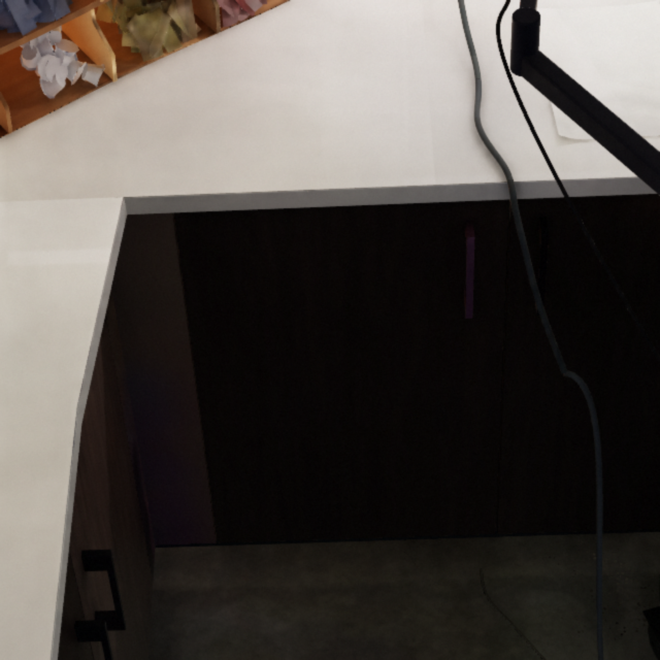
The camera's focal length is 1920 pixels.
Question: Does the gap between the lens and pixel [25, 134] exceed 400 cm? True or false?
Answer: false

Question: Check whether the distance from the camera to the cord at [497, 154] is below 200 cm. True or false?
Answer: false

Question: Please give distance of pixel [2, 51] from the cord at [497, 154]. Give it in cm.
Answer: Somewhere around 65 cm.

Question: Report the depth value at pixel [444, 251]. Give it in cm.
Answer: Somewhere near 256 cm.

Question: If I'm looking through this camera, how far away is pixel [171, 399]? Give it in cm.
Answer: It's roughly 277 cm from the lens.

Question: Please tell me the depth of pixel [2, 51] as seen from the camera. Give it in cm.
Answer: Close to 246 cm.

Question: Guess how far pixel [68, 431] is from the lens. Give it in cm.
Answer: Depth: 219 cm.

Question: depth from camera for pixel [241, 116]
Give it in cm.
Answer: That's 256 cm.

